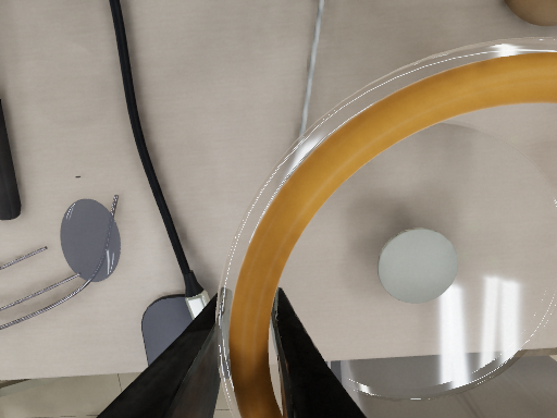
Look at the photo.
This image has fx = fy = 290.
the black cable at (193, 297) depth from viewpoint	0.156 metres
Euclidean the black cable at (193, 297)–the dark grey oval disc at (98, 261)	0.056 metres
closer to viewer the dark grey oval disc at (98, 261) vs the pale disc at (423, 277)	the pale disc
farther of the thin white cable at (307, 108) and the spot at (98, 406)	the spot at (98, 406)
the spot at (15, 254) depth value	0.166 metres
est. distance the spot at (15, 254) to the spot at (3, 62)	0.101 metres
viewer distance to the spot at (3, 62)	0.147 metres
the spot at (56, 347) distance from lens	0.176 metres
